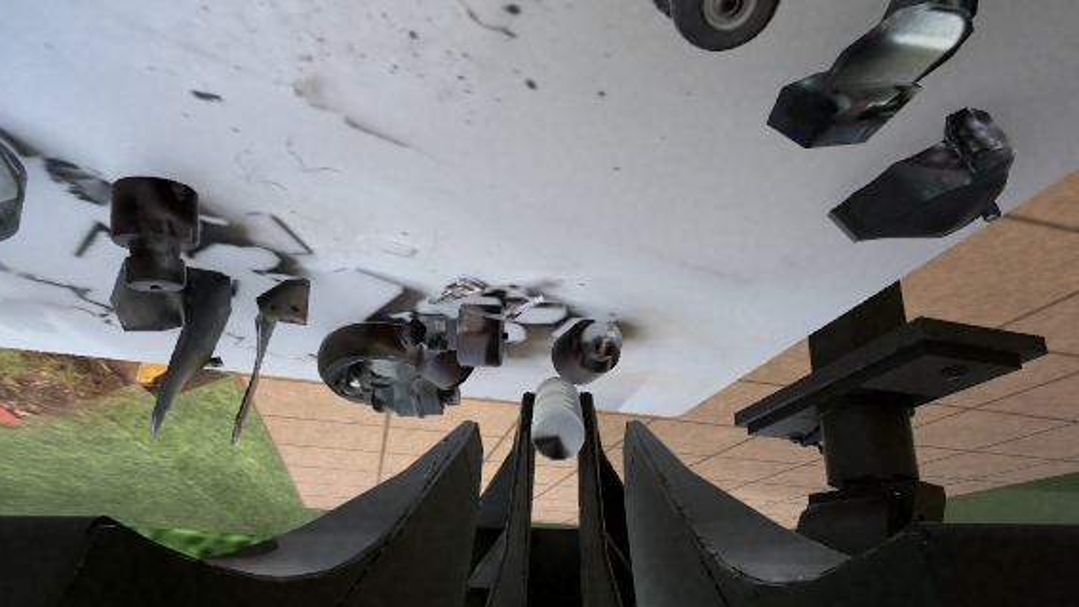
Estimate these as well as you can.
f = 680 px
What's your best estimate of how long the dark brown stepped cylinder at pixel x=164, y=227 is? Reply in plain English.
It's about 4.8 cm long.
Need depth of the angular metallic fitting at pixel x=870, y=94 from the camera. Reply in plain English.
Depth: 20.2 cm.
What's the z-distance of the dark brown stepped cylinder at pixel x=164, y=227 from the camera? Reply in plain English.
Roughly 28.3 cm from the viewpoint.
